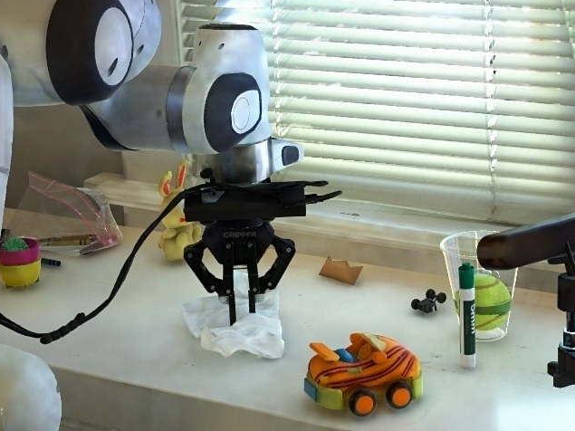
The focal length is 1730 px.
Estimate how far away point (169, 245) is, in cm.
229.9
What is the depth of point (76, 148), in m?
2.507
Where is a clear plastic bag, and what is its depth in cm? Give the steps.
Location: (59, 216)
Opposite edges: (18, 205), (122, 236)
Apparent span = sqrt((122 - 18)^2 + (236 - 205)^2) = 109 px
Physical span ≈ 15.0 cm
Distance = focal length * physical span / apparent span = 1730 * 15.0 / 109 = 238.1 cm
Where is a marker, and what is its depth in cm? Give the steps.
Location: (469, 323)
Opposite edges: (467, 289), (467, 369)
Apparent span = 369 - 289 = 80 px
Physical span ≈ 9.3 cm
Distance = focal length * physical span / apparent span = 1730 * 9.3 / 80 = 201.1 cm
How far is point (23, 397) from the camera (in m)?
1.346
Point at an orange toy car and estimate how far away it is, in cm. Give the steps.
Location: (396, 374)
Opposite edges: (306, 374), (422, 374)
Apparent span = 422 - 306 = 116 px
Physical span ≈ 12.4 cm
Distance = focal length * physical span / apparent span = 1730 * 12.4 / 116 = 184.9 cm
